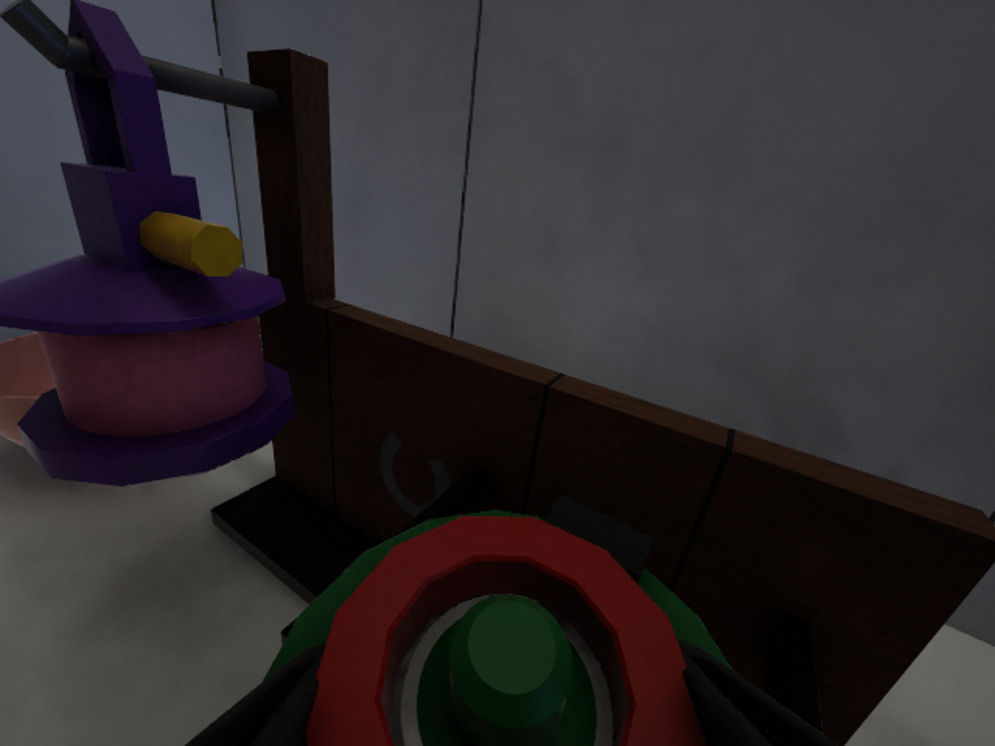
sensor-to-pin seen at <204, 258> distance ... 14.1 centimeters
lateral move to align with the pin seen at <204, 258> ... Left: 9.6 centimeters
the purple disc seen at <154, 453> lateral side relative to the gripper ... Left
forward gap from the gripper tips along the approach axis to the purple disc seen at <154, 453> ... 7.6 centimeters
the cover seen at <114, 145> left/right of gripper ... Left
